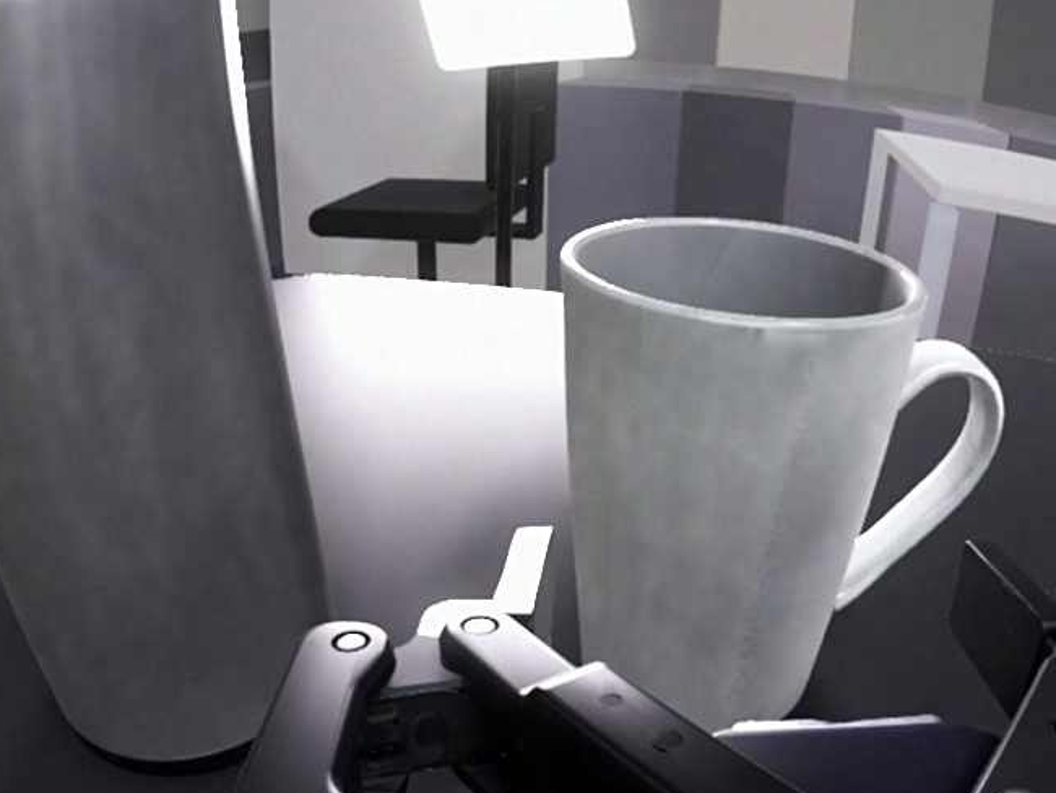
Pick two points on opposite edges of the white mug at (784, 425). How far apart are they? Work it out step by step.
True size: about 13.2 cm
Edges: (776, 224), (796, 701)
Apparent size = sqrt((796 - 776)^2 + (701 - 224)^2) = 477 px
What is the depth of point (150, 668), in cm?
16.5
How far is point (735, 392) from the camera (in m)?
0.152
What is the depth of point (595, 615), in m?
0.205
